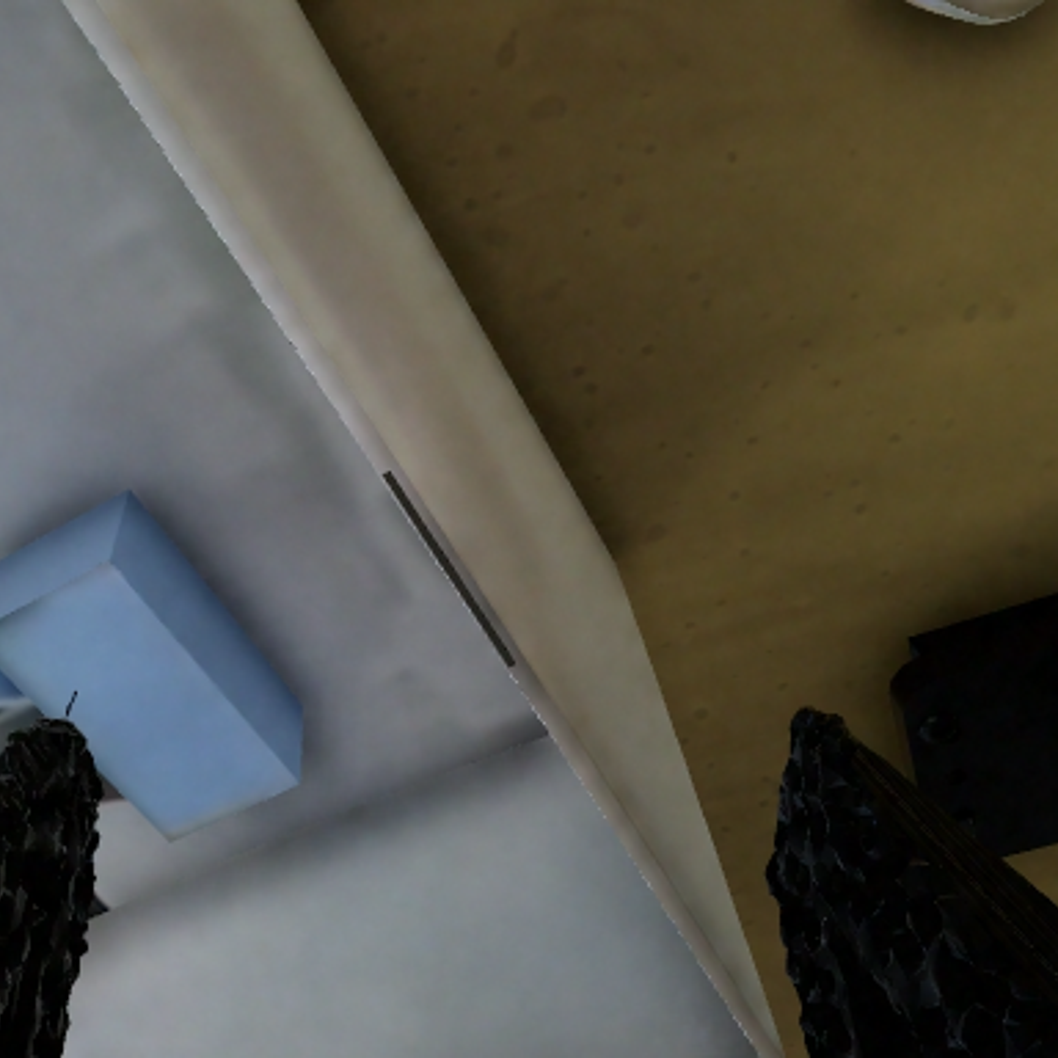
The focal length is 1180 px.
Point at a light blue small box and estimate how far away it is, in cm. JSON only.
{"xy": [136, 676], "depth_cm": 22.7}
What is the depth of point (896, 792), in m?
0.096
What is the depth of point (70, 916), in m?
0.106
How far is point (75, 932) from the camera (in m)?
0.109
